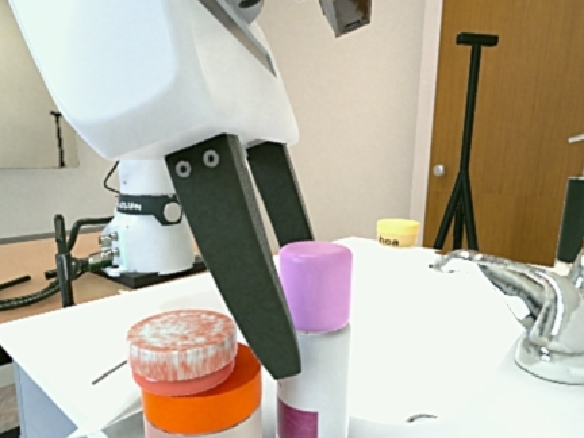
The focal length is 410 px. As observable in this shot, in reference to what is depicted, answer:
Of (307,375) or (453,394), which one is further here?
(453,394)

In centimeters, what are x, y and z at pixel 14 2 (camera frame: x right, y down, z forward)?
(-6.9, -5.3, 10.5)

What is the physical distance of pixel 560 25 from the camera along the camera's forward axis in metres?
1.646

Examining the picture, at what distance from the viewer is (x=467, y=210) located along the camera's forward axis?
4.062 ft

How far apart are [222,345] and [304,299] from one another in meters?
0.043

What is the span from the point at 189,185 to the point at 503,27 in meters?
2.022

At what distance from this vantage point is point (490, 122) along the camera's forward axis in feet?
6.020

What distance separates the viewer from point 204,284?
19.97 inches

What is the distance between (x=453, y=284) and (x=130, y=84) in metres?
0.591

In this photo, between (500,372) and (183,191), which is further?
(500,372)

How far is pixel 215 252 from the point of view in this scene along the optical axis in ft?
0.479

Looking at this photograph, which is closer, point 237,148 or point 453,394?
point 237,148

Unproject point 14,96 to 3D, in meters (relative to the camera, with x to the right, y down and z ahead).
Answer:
(-1.145, -0.496, 1.714)

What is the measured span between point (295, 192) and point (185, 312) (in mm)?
96

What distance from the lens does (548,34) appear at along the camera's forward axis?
5.492 ft

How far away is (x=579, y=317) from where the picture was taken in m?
0.287

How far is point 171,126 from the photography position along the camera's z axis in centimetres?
10.6
